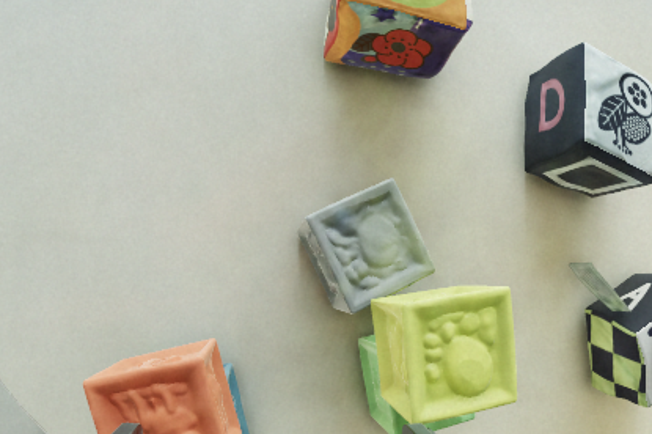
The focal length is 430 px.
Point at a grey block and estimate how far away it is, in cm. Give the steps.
Position in the image: (377, 242)
Edge pixels: (342, 199), (389, 297)
Size in pixels = √((389 − 342)² + (297 − 199)²) = 109 px
Physical size ≈ 5.7 cm
Depth = focal length × physical size ÷ size in pixels = 430 × 5.7 ÷ 109 = 22.5 cm
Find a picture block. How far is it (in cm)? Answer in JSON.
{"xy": [611, 112], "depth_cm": 20.4}
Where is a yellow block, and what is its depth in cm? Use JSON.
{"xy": [428, 348], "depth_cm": 17.5}
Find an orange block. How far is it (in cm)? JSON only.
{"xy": [178, 430], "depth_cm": 16.8}
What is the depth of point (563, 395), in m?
0.29
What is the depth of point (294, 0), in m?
0.28
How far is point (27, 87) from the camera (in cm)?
27.1
